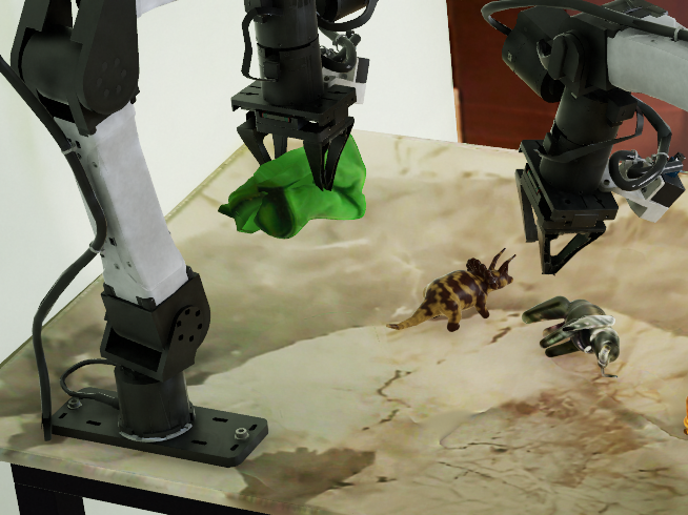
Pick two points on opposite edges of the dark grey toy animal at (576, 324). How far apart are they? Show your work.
Real size ≈ 5.7 cm
Endpoints: (566, 354), (585, 300)
Size in pixels = sqrt((585 - 566)^2 + (354 - 300)^2) = 57 px
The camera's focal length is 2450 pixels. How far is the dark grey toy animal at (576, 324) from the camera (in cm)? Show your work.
Distance = focal length * real size / size in pixels = 2450 * 5.7 / 57 = 245.0 cm
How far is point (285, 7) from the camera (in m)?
2.184
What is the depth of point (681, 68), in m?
2.010
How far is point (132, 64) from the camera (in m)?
2.024
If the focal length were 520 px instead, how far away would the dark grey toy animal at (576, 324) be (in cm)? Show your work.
Distance = focal length * real size / size in pixels = 520 * 5.7 / 57 = 52.0 cm
